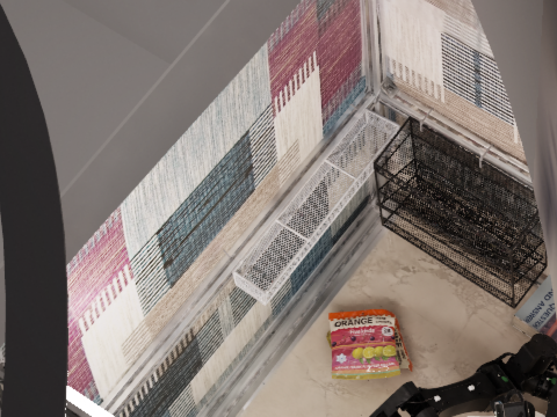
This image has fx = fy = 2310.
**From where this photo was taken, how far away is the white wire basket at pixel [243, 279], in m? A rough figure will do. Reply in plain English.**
Close to 4.3 m.

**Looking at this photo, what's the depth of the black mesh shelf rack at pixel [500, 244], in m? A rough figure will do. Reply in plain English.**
The camera is 4.3 m from the black mesh shelf rack at pixel [500, 244].

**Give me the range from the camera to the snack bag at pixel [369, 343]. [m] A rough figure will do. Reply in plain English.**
About 4.6 m.

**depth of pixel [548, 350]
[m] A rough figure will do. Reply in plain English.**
Estimated at 4.4 m.

